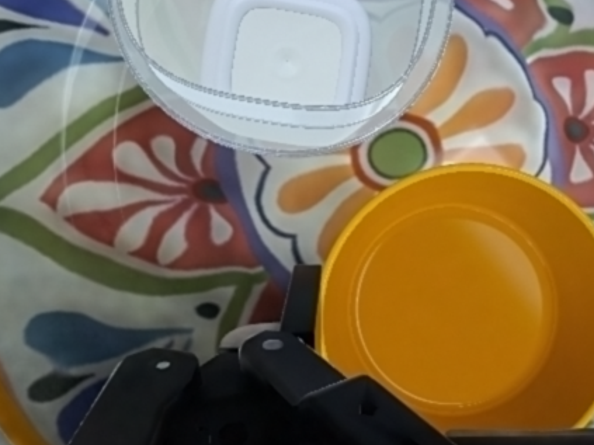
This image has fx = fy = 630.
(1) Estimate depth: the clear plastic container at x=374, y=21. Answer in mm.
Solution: approximately 185mm
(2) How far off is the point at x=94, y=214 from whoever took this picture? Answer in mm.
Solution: approximately 181mm
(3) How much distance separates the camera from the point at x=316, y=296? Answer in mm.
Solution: approximately 138mm
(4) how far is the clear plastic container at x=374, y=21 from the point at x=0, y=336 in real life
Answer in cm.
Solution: approximately 13.4cm
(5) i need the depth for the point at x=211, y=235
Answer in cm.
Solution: approximately 18.5cm
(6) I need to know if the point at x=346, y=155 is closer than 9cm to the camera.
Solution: nope
